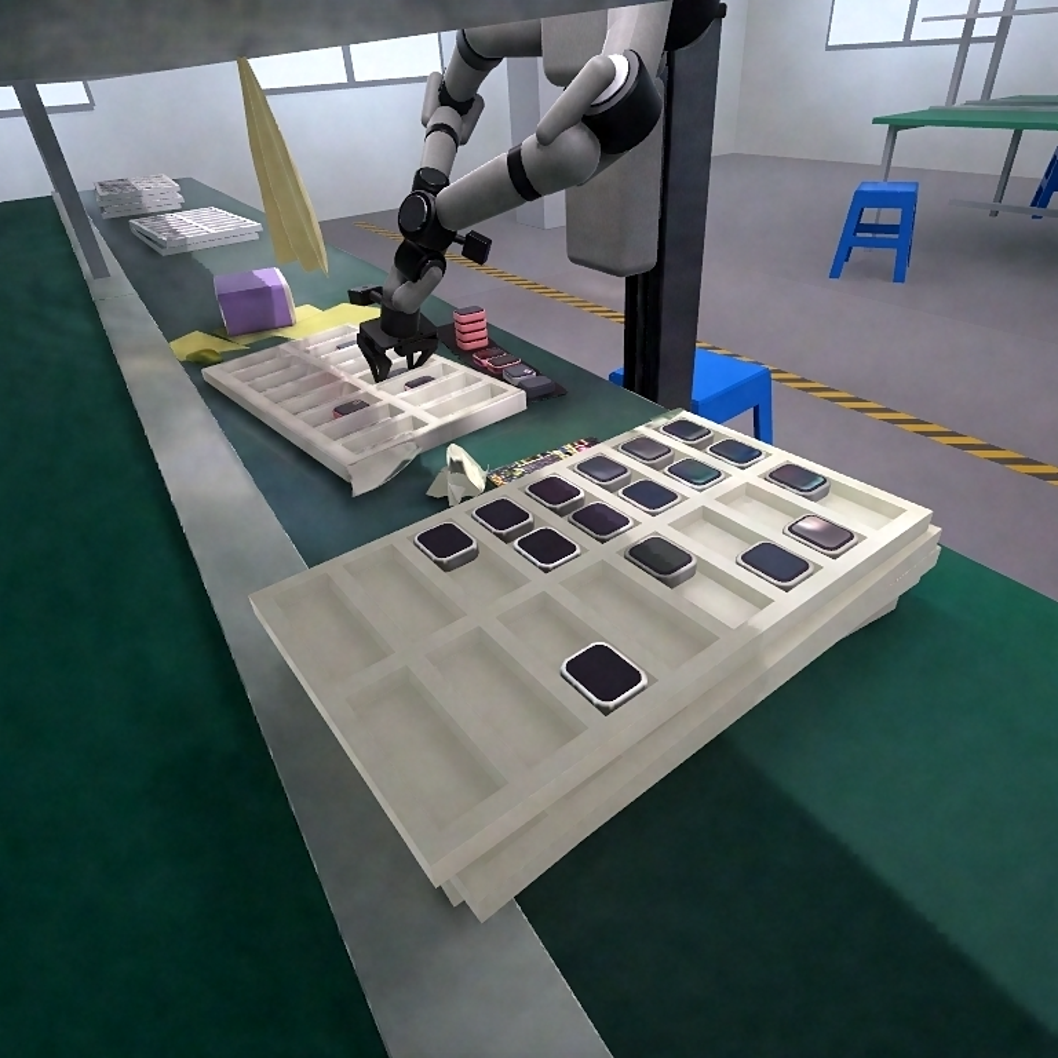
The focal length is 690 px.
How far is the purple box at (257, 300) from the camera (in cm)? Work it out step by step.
Real size ~ 13.6 cm
Opposite edges: (220, 307), (291, 294)
Apparent size = sqrt((291 - 220)**2 + (307 - 294)**2) = 72 px
Depth = focal length * real size / apparent size = 690 * 13.6 / 72 = 130.3 cm
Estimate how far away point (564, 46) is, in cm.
104.2
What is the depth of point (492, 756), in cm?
39.2
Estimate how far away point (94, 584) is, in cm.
72.3
